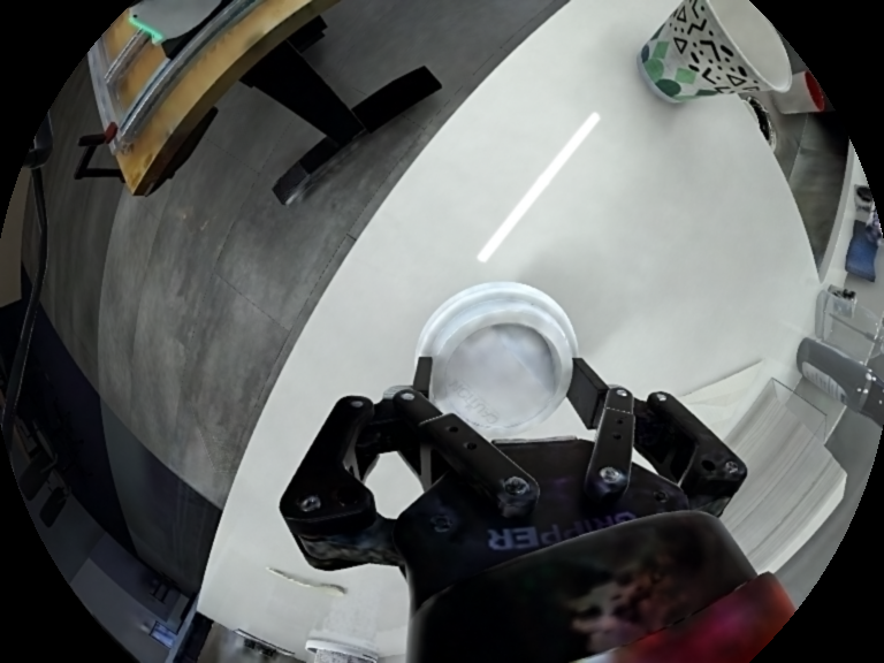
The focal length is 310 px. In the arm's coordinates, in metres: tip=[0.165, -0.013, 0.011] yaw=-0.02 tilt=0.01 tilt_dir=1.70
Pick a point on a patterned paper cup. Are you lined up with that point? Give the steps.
Patterned paper cup: at (667, 62)
Spot straight below the gripper: (484, 329)
Gap right in the picture ≈ 0.125 m
Gap up in the picture ≈ 0.218 m
Picture right, in the arm's axes = (cos(yaw), sin(yaw)) = (cos(-0.02), sin(-0.02)) = (1.000, -0.020)
Picture up, in the arm's axes = (-sin(yaw), cos(yaw)) = (0.020, 1.000)
Move = gap right × picture right + gap up × picture up = 0.125 × (1.000, -0.020) + 0.218 × (0.020, 1.000) = (0.129, 0.215) m
Target = tip + move = (0.165, -0.013) + (0.129, 0.215) = (0.294, 0.202) m
Length of the move = √(0.129² + 0.215²) = 0.251 m
Lined up (within 0.02 m)? 0.251 ≥ 0.02, so no
